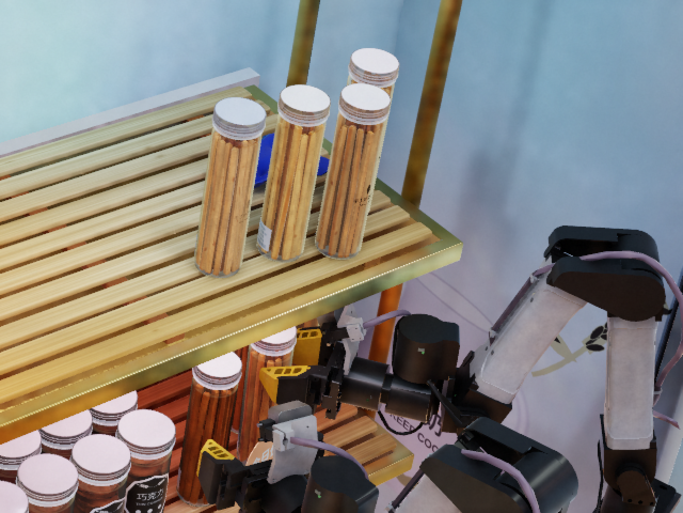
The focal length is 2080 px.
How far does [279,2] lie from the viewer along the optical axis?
8.716 ft

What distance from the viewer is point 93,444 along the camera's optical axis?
2.314m

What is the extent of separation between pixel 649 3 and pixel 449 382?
513 mm

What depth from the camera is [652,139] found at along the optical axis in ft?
8.337

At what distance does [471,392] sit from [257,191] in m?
0.341

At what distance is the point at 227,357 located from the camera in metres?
2.381

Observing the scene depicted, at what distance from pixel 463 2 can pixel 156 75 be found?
1.409 ft

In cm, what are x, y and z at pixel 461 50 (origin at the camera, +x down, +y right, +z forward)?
(-27.2, 15.9, 275.3)

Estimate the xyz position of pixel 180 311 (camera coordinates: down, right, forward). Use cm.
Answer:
(6.0, -17.4, 225.7)

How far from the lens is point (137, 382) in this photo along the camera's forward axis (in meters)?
2.168

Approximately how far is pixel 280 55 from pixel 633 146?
1.577 feet

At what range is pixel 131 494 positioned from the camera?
7.762ft

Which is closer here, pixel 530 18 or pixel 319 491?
pixel 319 491

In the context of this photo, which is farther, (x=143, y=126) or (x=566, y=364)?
(x=566, y=364)

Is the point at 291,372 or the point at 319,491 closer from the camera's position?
the point at 319,491

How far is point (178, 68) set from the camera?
102.21 inches

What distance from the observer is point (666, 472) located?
274.5cm
